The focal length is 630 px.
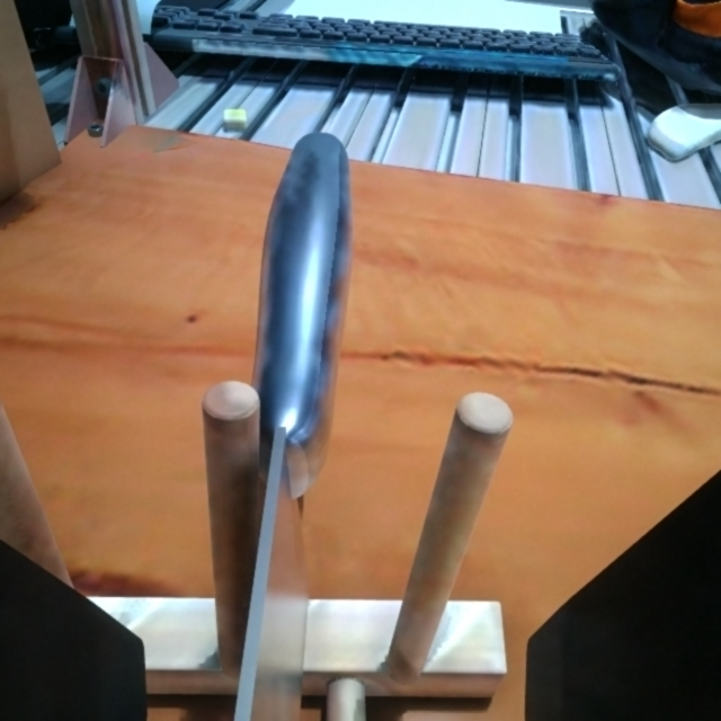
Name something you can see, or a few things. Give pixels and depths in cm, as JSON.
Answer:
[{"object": "wooden dish rack", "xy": [429, 625], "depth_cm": 14.1}, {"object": "black keyboard", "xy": [518, 52], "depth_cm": 50.8}, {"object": "knife", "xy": [322, 225], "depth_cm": 15.1}]

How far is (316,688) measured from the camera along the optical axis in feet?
0.55

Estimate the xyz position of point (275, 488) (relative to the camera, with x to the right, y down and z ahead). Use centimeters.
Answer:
(-1.4, 2.1, 10.4)

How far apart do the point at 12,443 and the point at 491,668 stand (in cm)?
12.6

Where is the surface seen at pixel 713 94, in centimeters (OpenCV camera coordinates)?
(29.2, -22.0, 52.1)

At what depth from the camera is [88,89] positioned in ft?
1.36

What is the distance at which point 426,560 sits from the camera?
0.13m

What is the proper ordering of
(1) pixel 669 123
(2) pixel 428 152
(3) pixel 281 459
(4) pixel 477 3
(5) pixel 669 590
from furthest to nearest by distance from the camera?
1. (4) pixel 477 3
2. (1) pixel 669 123
3. (2) pixel 428 152
4. (3) pixel 281 459
5. (5) pixel 669 590

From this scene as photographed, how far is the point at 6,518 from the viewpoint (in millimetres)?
113

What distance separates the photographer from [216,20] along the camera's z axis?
53.1cm

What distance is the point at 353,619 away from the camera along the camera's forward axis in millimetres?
170

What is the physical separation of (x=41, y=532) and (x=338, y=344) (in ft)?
0.23

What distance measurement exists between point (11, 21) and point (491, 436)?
0.35 metres

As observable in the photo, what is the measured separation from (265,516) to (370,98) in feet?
1.50

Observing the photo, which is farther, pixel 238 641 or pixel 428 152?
pixel 428 152

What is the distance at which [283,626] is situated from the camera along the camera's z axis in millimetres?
114

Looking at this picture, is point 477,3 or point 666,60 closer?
point 666,60

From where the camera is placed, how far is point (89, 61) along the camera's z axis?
405mm
